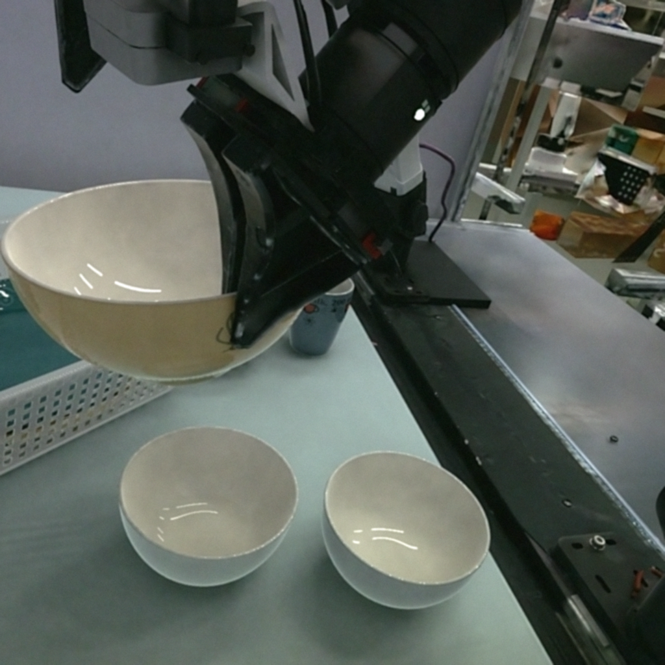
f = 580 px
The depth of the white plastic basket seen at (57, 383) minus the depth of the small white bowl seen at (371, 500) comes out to -7.4cm.
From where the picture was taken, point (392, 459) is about 45.7cm away.
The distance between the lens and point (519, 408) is 66.1cm.
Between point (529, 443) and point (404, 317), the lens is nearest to point (529, 443).
